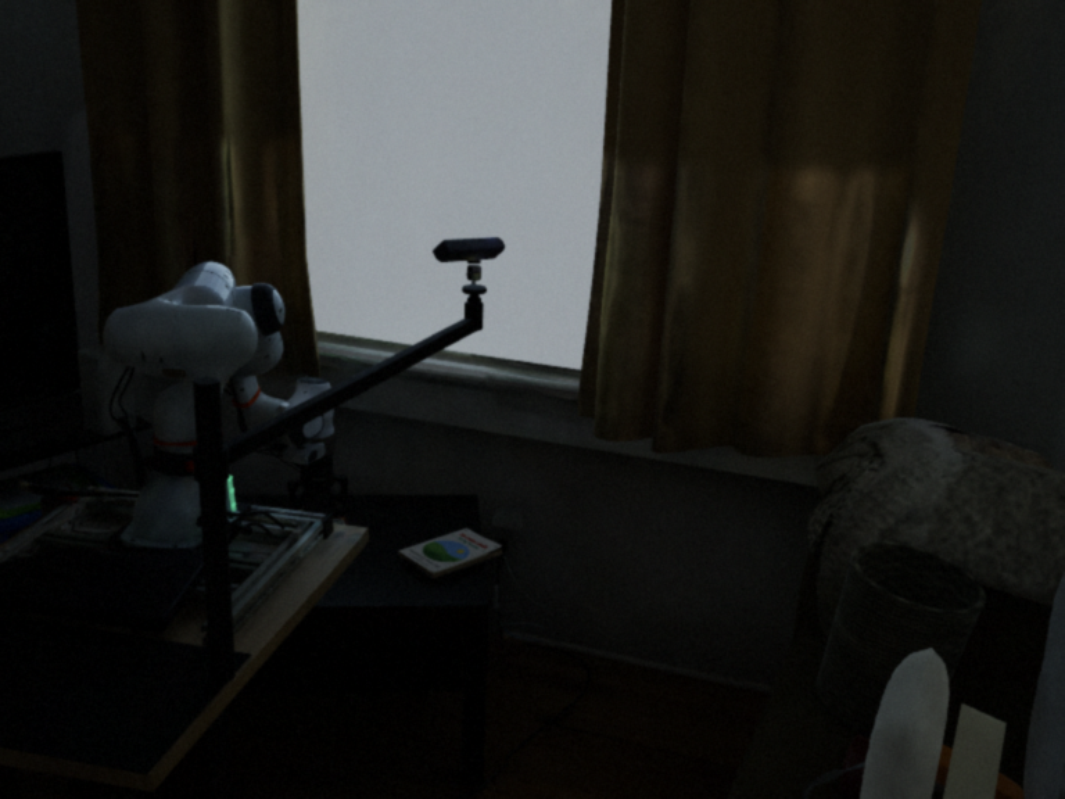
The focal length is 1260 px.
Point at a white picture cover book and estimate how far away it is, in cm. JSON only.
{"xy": [461, 554], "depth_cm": 278.3}
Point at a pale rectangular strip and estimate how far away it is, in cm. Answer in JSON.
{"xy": [972, 767], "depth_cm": 184.2}
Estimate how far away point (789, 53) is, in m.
2.450
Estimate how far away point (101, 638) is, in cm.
194.4
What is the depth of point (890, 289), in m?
2.597
